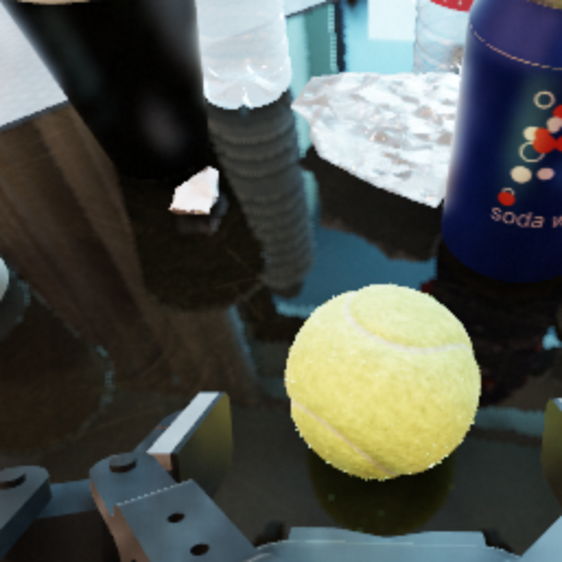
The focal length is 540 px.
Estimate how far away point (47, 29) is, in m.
0.216
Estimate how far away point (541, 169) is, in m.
0.183
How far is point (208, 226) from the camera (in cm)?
26.7
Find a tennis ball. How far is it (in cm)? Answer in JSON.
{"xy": [383, 375], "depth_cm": 14.4}
